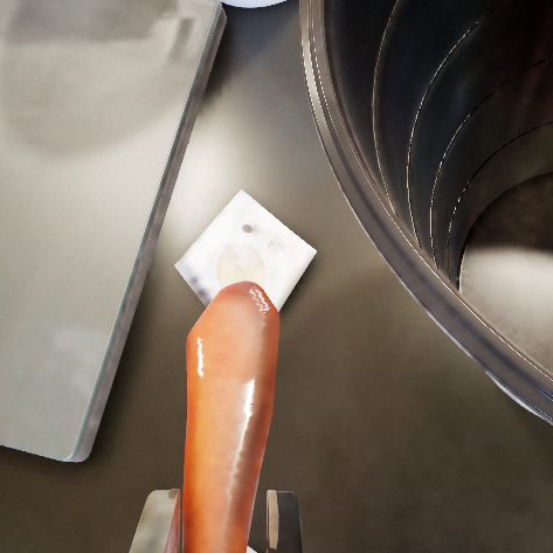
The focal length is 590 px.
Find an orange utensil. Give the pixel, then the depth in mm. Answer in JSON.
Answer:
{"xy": [225, 482], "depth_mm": 136}

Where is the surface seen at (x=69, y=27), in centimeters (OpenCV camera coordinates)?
(-18.4, -22.2, 51.0)

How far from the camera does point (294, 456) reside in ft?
1.25

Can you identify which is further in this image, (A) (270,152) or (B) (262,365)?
(A) (270,152)

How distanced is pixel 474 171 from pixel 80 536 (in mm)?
339

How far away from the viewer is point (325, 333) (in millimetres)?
401

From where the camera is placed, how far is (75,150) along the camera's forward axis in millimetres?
464

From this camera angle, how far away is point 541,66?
0.31 meters

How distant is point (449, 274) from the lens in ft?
1.11

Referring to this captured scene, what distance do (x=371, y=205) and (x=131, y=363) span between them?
0.33 metres

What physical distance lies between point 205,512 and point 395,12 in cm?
17.7

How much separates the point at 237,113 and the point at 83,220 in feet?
0.49

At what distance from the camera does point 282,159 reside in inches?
17.75

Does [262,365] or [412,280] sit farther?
[262,365]

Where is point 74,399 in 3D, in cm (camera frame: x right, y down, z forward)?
(-13.5, 8.1, 39.7)

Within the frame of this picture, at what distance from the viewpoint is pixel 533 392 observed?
0.11 m

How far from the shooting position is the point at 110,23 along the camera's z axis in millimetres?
501

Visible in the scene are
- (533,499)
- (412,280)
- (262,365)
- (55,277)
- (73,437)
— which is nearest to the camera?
(412,280)
